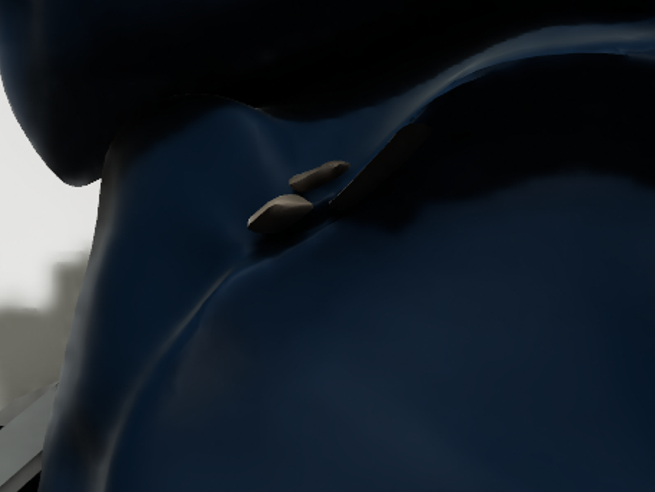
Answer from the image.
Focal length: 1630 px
depth reading for the spot at [105, 263] - 0.112 m
the spot at [570, 456] depth (from camera) - 0.103 m
distance camera to the spot at [246, 295] - 0.103 m
camera depth of the spot at [46, 486] - 0.118 m
distance camera to the spot at [395, 240] - 0.107 m
